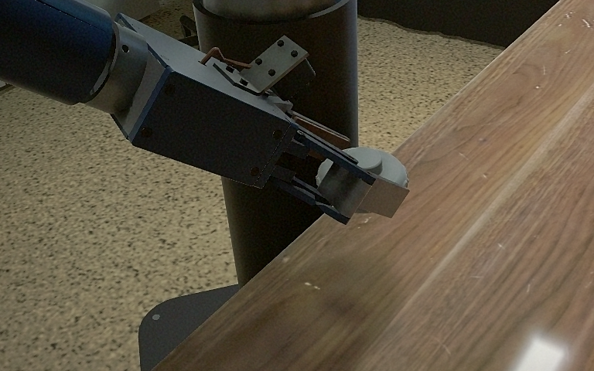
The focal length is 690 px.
The distance between the lens and the surface at column 352, row 171 is 37.2 centimeters.
The distance of the surface at column 414, row 226 from the surface at column 352, row 171 is about 19.3 centimeters.
From where the picture was taken, the surface at column 311, row 179 is about 70.7 centimeters away.
The surface at column 561, row 338 is at a depth of 45.1 centimeters.
Of the surface at column 414, row 226 and the surface at column 140, row 225, the shallower in depth is the surface at column 414, row 226.
When the surface at column 63, row 329 and the surface at column 483, row 280 are compared by distance to the camera, the closer is the surface at column 483, row 280.
